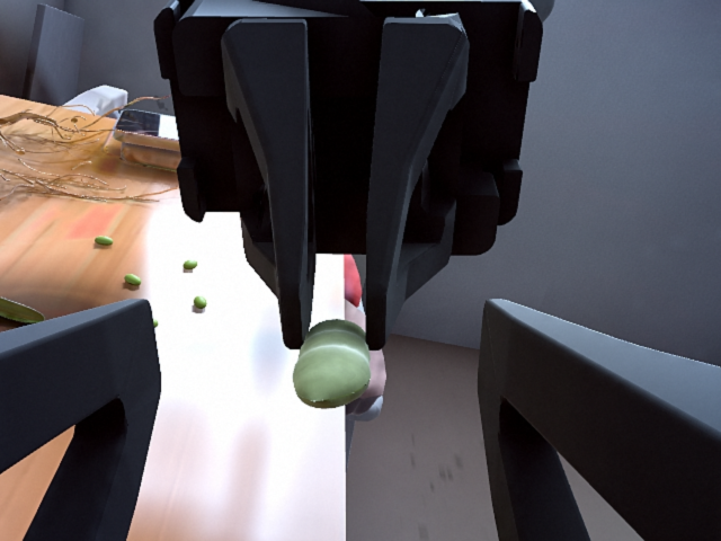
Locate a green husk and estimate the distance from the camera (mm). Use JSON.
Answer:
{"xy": [9, 311], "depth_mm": 355}

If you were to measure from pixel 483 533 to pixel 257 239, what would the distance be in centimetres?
130.5

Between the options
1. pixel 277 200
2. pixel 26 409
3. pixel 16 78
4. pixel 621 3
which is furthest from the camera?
pixel 621 3

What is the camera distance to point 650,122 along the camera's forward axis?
1722 mm

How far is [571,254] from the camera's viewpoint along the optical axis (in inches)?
73.68

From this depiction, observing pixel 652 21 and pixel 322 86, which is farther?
pixel 652 21

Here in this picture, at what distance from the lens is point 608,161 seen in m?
1.763

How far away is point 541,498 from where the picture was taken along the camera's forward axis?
0.078 m

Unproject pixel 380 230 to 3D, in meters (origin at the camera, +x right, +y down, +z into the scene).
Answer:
(0.004, -0.007, 0.133)

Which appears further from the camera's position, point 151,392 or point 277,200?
point 277,200

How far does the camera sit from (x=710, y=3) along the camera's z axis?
5.271 feet

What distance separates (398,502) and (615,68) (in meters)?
1.094

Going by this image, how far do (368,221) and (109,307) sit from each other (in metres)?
0.060

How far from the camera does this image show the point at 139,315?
0.292 feet

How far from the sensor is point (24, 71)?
1421mm

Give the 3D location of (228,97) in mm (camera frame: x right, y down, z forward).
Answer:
(-32, -42, 175)

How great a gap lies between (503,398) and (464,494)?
144.6 centimetres

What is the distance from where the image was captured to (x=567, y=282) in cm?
190.8
